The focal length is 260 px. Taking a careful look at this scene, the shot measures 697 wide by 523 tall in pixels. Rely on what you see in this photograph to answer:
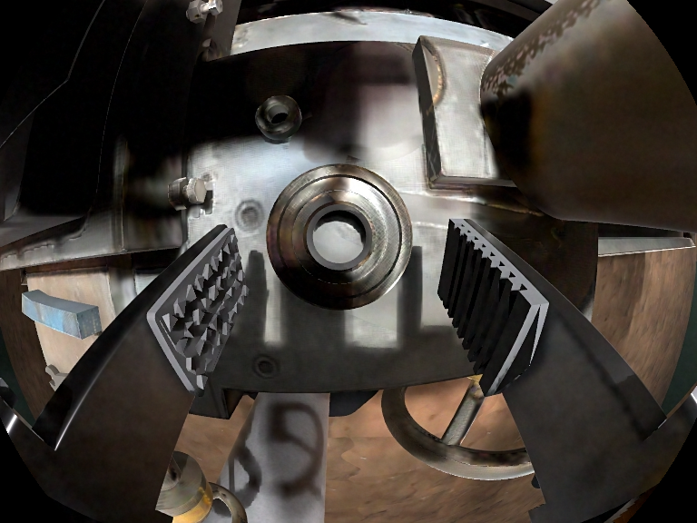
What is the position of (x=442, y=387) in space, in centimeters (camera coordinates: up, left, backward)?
(-48.6, -36.3, -89.4)

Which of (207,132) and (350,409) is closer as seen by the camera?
(207,132)

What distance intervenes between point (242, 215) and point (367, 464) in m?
1.243

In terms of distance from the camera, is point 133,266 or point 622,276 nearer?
point 133,266

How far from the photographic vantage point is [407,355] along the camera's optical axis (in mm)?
114

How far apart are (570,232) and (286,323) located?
159mm

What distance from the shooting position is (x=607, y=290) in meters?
0.891

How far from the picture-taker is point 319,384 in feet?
0.376

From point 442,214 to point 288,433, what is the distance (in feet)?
1.401

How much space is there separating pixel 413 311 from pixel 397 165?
0.064 meters

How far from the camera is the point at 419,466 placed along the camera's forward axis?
94.2cm

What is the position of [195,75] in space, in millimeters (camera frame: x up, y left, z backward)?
(97, 80, -97)

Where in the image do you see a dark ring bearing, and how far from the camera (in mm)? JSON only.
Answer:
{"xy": [354, 186], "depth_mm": 86}

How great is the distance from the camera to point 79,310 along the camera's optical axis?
0.076m

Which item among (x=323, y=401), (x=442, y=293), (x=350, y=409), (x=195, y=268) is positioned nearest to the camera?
(x=195, y=268)

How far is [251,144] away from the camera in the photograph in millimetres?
102

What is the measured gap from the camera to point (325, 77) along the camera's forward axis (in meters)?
0.100

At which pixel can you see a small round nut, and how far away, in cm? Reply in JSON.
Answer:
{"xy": [288, 104], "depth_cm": 9.3}

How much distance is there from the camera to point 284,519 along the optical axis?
0.664 ft
